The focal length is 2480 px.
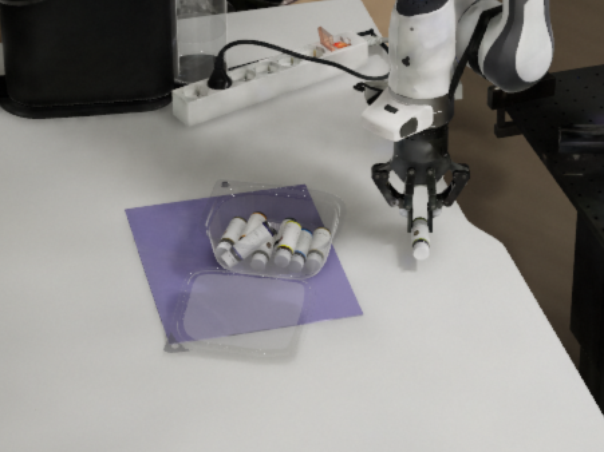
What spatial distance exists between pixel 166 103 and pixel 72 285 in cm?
47.4

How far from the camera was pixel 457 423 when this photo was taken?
120.93 inches

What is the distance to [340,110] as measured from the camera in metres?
3.697

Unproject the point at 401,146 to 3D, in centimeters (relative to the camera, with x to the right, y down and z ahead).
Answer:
(13.2, -10.6, 329.7)

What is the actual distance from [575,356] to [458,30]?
4.295 ft

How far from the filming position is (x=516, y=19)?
3.172 m

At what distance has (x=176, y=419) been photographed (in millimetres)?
3085

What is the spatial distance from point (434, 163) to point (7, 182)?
635mm

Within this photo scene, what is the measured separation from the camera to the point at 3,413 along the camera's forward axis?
309.7 cm

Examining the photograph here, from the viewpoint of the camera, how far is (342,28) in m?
3.904

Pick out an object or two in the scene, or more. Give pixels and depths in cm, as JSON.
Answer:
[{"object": "white power strip", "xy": [285, 79], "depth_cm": 372.4}]

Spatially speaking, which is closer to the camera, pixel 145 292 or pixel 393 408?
pixel 393 408

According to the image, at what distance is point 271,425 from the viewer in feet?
10.077

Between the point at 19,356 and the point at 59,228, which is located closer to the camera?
the point at 19,356

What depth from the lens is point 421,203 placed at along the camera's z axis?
3484 mm

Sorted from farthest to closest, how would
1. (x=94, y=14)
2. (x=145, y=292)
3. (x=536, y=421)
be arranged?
(x=94, y=14)
(x=145, y=292)
(x=536, y=421)

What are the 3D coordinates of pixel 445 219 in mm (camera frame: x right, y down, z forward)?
(200, -8, 3450)

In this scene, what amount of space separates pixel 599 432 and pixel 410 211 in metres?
0.470
